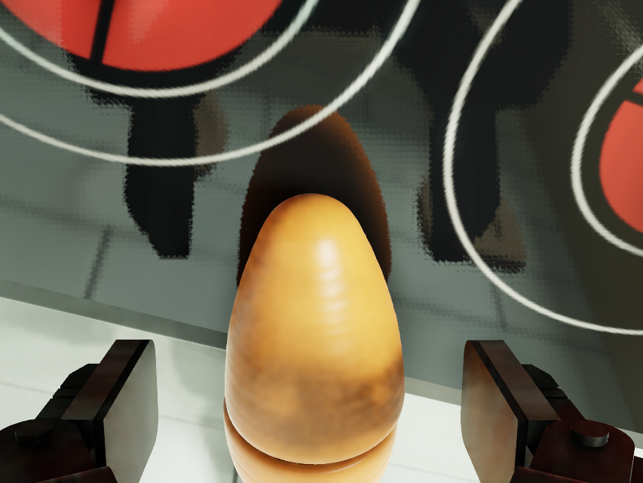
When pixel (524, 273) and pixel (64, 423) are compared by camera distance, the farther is pixel (524, 273).
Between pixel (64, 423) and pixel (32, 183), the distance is 52 mm.
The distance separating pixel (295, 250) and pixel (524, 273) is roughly 58 mm.
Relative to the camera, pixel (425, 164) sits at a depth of 139 mm.
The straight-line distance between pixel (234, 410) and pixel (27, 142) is 63 mm.
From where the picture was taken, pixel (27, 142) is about 135 mm away.
